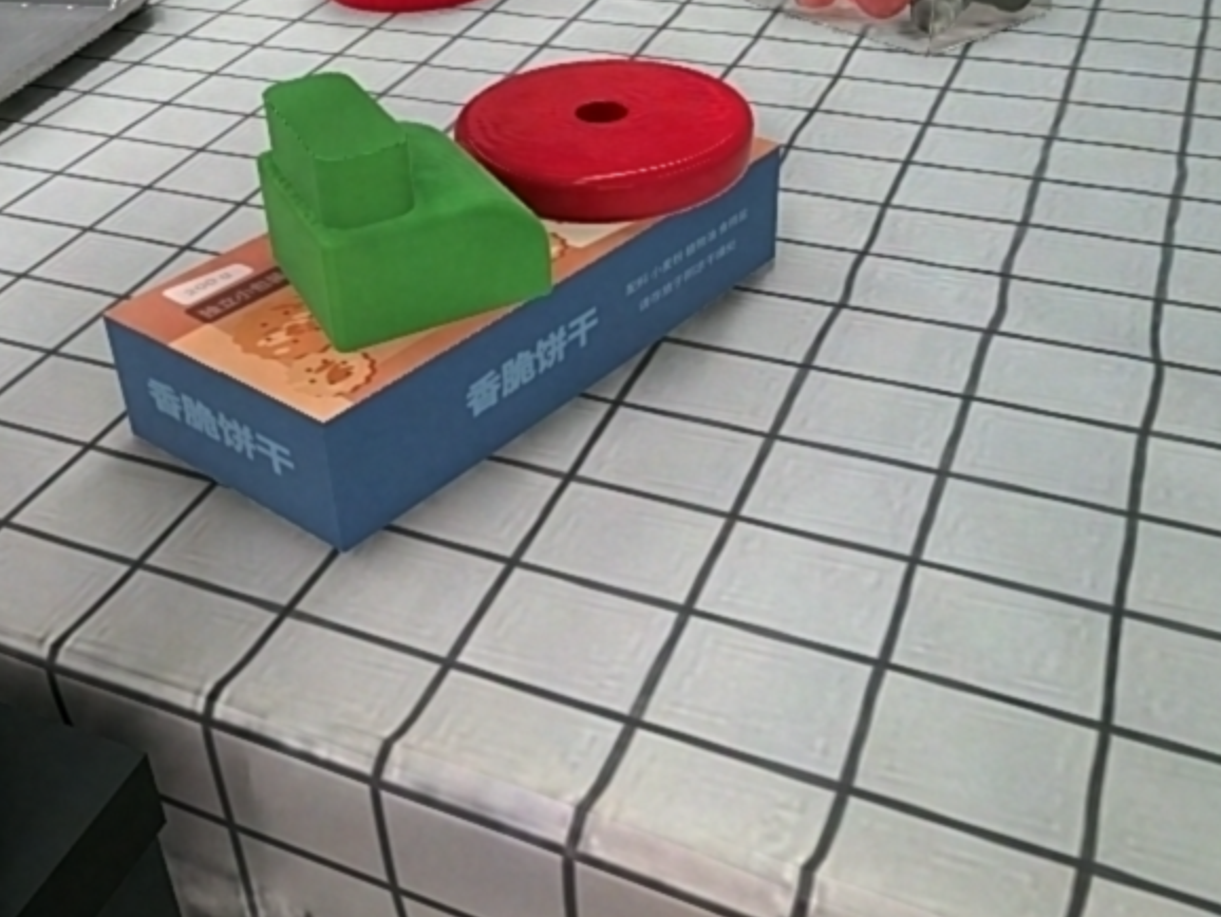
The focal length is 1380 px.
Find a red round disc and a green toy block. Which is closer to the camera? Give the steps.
Red round disc: at (615, 125), depth ≈ 44.2 cm
Green toy block: at (355, 254), depth ≈ 35.9 cm
Depths: 35.9 < 44.2
Closer: green toy block
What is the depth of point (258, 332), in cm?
38.5
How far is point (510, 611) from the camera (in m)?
0.348
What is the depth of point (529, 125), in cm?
44.7
